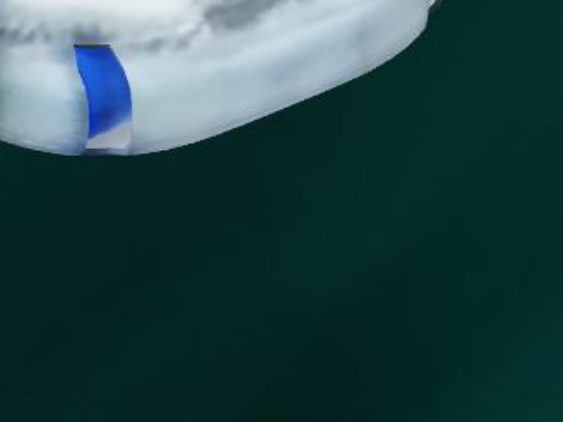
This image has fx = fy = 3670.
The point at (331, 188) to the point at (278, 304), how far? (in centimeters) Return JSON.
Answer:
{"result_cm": 3}
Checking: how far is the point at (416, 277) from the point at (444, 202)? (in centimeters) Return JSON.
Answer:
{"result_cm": 2}
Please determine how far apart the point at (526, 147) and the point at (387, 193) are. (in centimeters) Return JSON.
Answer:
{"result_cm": 3}
